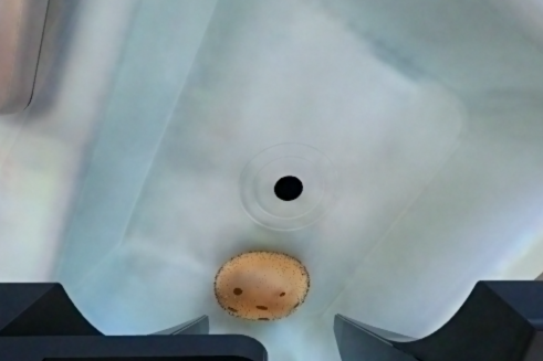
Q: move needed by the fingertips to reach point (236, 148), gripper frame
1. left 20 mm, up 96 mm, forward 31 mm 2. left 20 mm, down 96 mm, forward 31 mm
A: 1.
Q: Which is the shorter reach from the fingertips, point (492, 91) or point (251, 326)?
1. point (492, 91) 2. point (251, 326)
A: 2.
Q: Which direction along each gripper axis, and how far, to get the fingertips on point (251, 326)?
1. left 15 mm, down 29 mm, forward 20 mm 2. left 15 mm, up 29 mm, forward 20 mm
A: 1.
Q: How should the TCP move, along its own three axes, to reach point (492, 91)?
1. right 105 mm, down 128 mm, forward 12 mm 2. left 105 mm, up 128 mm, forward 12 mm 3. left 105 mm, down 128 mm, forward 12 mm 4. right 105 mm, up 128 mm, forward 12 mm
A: 4.
